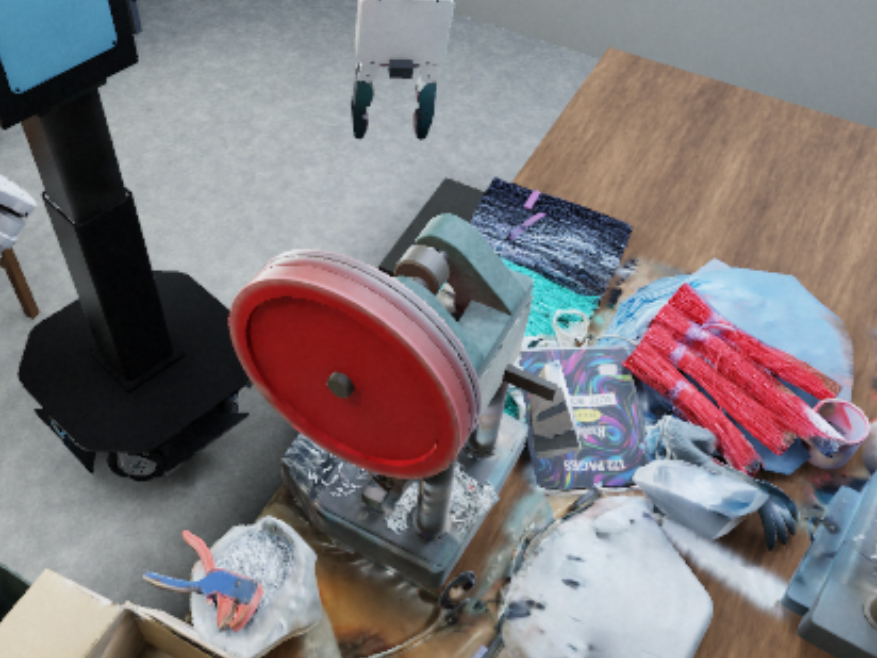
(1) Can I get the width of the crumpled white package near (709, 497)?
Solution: 95 millimetres
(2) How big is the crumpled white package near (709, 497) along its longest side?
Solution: 159 millimetres
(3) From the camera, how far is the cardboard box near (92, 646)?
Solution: 1166 millimetres
